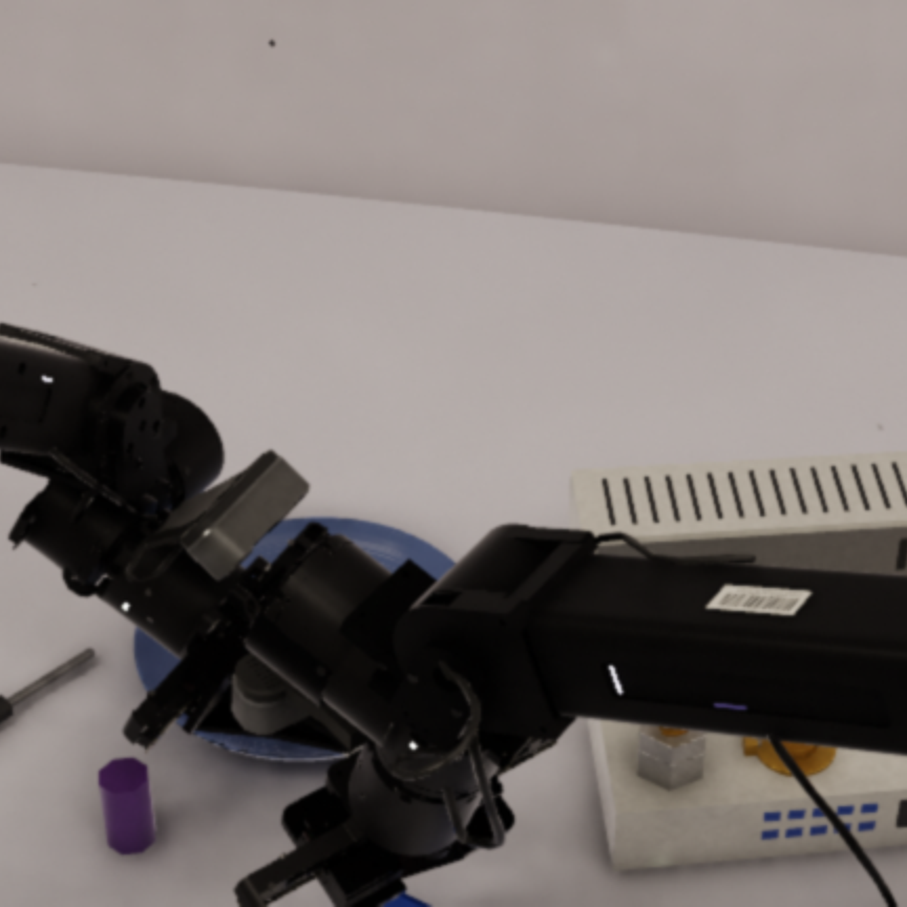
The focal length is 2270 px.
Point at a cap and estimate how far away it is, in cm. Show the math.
Pixel: (124, 788)
Edge pixels: (120, 758), (133, 854)
Apparent span = √((133 − 120)² + (854 − 758)²) = 97 px
Actual span ≈ 5.2 cm
Depth = focal length × actual span ÷ apparent span = 2270 × 5.2 ÷ 97 = 121.7 cm
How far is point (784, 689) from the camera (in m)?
0.81
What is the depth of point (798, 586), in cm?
82.6
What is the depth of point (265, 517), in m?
1.13
